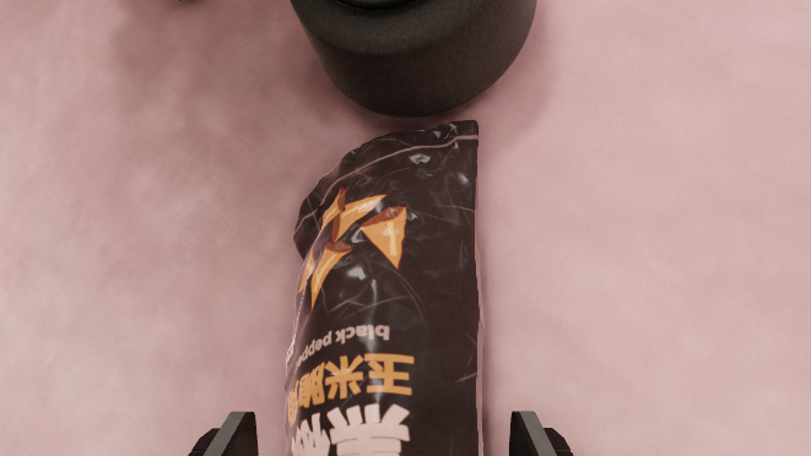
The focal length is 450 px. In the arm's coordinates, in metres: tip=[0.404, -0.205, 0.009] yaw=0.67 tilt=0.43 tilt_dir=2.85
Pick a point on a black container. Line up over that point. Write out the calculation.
Black container: at (400, 53)
Spot straight below the gripper: (402, 406)
Gap right in the image ~ 0.011 m
Gap up in the image ~ 0.127 m
Image right, in the arm's axes = (cos(yaw), sin(yaw)) = (cos(0.67), sin(0.67)) = (0.784, 0.621)
Image up, in the arm's axes = (-sin(yaw), cos(yaw)) = (-0.621, 0.784)
Move = gap right * image right + gap up * image up = 0.011 * (0.784, 0.621) + 0.127 * (-0.621, 0.784) = (-0.070, 0.106) m
Target = tip + move = (0.404, -0.205) + (-0.070, 0.106) = (0.334, -0.099) m
Distance to move = sqrt((-0.070)**2 + 0.106**2) = 0.127 m
Lined up to begin with (within 0.02 m)? 0.127 >= 0.02, so no
